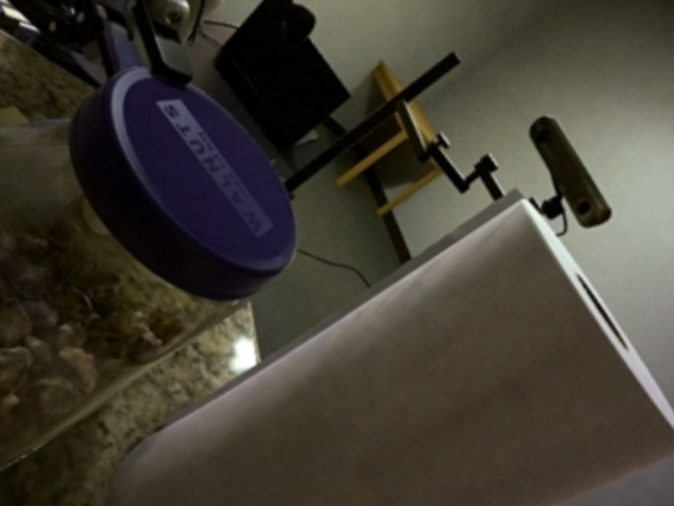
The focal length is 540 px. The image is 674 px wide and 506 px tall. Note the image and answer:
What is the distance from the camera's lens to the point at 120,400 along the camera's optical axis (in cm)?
36.3

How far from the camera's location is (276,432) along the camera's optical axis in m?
0.259

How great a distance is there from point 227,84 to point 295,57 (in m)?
0.195

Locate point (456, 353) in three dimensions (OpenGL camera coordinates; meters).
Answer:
(0.048, -0.040, -0.217)

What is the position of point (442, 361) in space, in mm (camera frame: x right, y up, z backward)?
(43, -44, -220)

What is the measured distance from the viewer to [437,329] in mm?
226

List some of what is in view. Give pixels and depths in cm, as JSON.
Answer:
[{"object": "black angular box", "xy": [281, 73], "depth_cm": 146.8}, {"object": "white paper towel roll", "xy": [364, 410], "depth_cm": 23.4}]

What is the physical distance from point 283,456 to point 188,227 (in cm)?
11.6

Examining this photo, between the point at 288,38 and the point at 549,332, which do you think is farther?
the point at 288,38

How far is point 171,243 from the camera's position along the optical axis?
0.678ft

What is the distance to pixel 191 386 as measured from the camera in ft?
1.374

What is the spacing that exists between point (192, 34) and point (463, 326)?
720 mm

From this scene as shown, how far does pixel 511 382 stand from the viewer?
0.672 feet

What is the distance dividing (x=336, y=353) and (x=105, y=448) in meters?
0.173

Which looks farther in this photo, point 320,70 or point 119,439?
point 320,70

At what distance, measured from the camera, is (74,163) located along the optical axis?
20.9cm

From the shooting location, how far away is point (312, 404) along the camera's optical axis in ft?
0.827

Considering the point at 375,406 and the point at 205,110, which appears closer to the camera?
the point at 375,406
